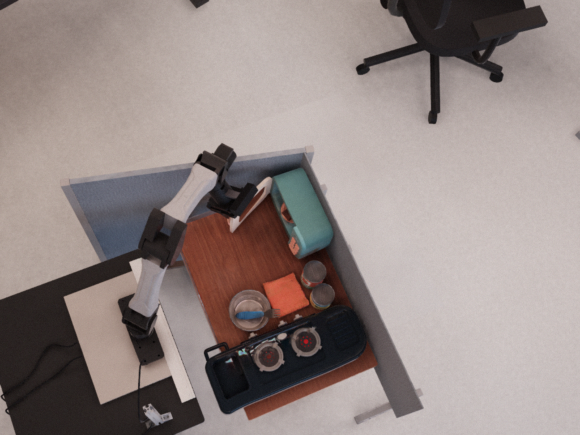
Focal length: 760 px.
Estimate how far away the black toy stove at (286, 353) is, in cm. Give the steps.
Actual span ≈ 45.0 cm
Edges: (210, 384), (360, 323)
Apparent span = √((360 − 210)² + (384 − 323)²) = 162 px
Depth = focal length × actual span ÷ apparent span = 760 × 45.0 ÷ 162 = 211.1 cm
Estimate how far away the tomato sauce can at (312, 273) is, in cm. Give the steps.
Actual span ≈ 6.4 cm
Edges: (303, 269), (323, 279)
Apparent span = √((323 − 303)² + (279 − 269)²) = 22 px
Depth = focal length × actual span ÷ apparent span = 760 × 6.4 ÷ 22 = 221.1 cm
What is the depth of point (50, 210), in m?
2.961
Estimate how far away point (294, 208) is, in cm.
212.5
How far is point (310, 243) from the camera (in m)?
2.113
